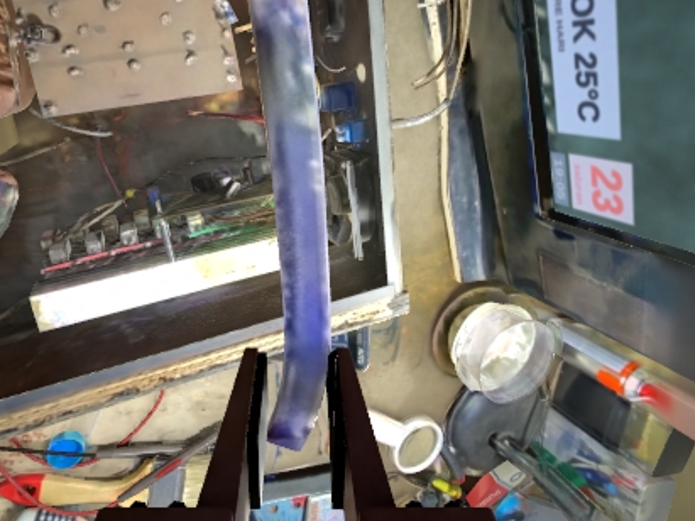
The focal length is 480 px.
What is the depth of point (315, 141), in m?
0.129
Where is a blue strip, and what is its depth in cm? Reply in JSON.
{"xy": [295, 65], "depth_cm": 12.3}
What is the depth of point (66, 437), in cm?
43.2
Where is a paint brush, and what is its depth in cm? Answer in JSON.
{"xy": [54, 484], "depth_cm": 43.5}
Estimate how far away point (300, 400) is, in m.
0.156
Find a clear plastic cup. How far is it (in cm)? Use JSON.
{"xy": [541, 350], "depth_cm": 55.4}
